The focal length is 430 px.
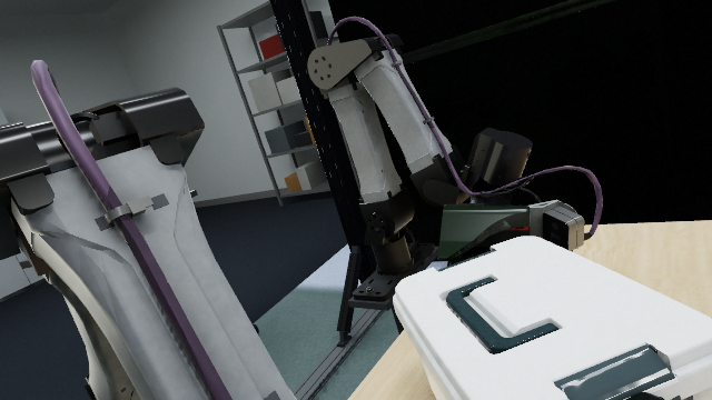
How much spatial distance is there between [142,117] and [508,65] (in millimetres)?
1707

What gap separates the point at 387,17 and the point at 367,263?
1.052 meters

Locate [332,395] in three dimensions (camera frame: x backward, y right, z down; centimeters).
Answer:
(-148.0, -8.2, 67.1)

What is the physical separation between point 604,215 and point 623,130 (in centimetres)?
33.9

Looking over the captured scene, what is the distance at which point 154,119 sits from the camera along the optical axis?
7.42 inches

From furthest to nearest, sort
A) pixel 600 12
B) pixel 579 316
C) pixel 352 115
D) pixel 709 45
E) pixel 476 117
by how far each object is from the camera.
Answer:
1. pixel 476 117
2. pixel 600 12
3. pixel 709 45
4. pixel 352 115
5. pixel 579 316

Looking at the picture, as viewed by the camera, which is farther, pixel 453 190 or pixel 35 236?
pixel 453 190

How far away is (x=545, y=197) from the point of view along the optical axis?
69.48 inches

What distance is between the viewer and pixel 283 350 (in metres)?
1.842

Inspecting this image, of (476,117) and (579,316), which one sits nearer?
(579,316)

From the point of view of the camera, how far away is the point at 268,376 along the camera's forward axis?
181mm

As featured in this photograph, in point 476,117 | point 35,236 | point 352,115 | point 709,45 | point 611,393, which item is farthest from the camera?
point 476,117

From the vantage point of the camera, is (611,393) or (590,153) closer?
(611,393)

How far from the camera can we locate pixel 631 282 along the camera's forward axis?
34.8cm

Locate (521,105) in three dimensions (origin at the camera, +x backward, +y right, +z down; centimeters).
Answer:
(-169.5, 65.0, -37.4)

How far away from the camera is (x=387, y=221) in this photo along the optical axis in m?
0.715

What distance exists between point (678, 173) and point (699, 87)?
0.901 feet

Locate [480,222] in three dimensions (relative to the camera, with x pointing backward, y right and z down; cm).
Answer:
(-50.3, 14.5, 2.7)

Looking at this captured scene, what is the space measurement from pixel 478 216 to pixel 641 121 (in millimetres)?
1270

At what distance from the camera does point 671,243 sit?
0.644 m

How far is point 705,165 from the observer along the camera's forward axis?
4.277 feet

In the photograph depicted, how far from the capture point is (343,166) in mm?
1757

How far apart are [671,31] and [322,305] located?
68.06 inches
